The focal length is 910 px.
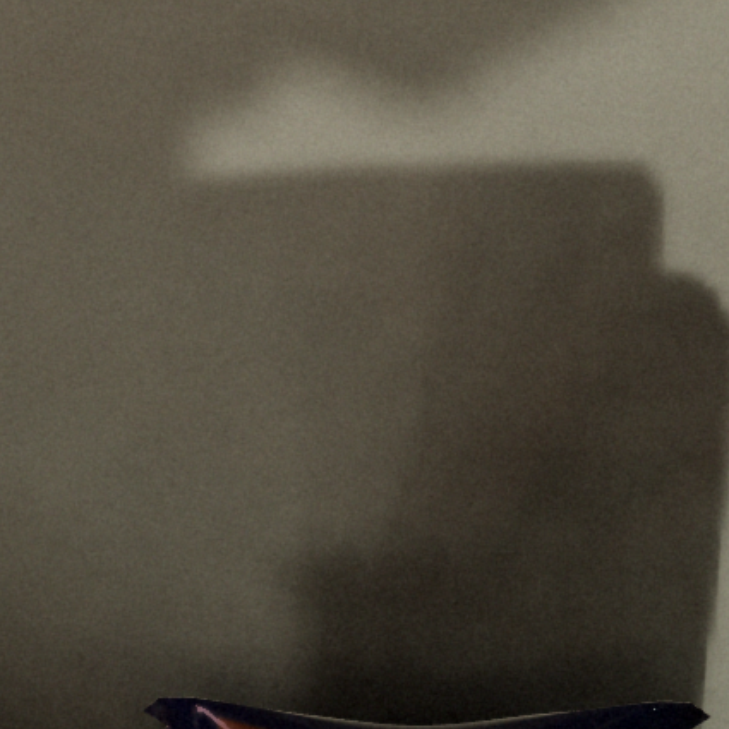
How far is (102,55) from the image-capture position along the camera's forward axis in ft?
0.31

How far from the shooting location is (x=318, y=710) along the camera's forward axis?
0.364 feet

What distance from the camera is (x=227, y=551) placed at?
10.7 centimetres

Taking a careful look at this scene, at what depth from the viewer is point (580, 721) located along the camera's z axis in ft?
0.28

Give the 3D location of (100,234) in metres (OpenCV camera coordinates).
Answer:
(-0.030, -0.015, 0.099)

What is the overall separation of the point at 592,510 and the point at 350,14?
6.1cm

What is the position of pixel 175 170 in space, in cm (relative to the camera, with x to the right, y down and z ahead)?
(-2.0, -2.1, 9.7)

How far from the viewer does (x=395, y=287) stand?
0.10m

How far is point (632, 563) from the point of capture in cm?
10.2

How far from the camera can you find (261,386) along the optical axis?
10.1 centimetres

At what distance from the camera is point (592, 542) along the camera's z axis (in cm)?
10.2

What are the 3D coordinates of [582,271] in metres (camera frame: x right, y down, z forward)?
(0.023, -0.010, 0.095)

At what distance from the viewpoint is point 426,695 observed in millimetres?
109
